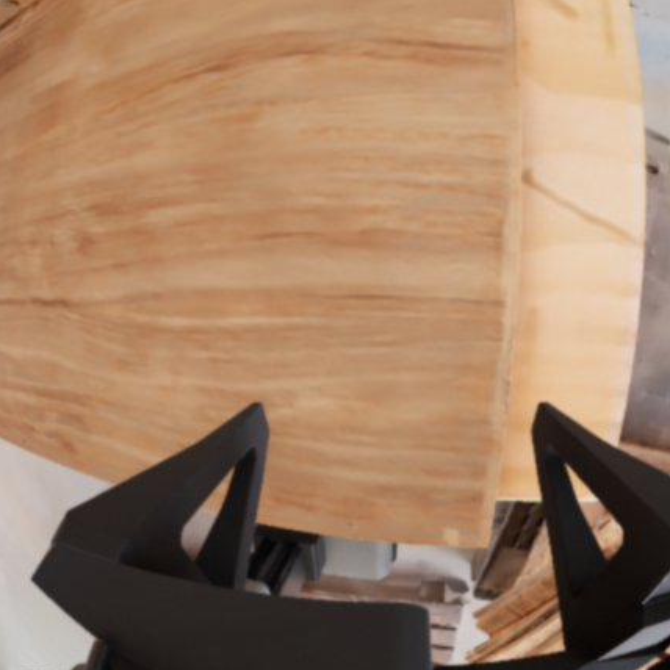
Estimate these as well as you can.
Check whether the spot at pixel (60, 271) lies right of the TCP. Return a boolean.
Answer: false
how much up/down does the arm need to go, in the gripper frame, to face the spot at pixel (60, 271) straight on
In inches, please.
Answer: up: 1.0 inches
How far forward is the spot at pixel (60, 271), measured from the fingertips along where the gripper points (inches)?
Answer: 2.9 inches
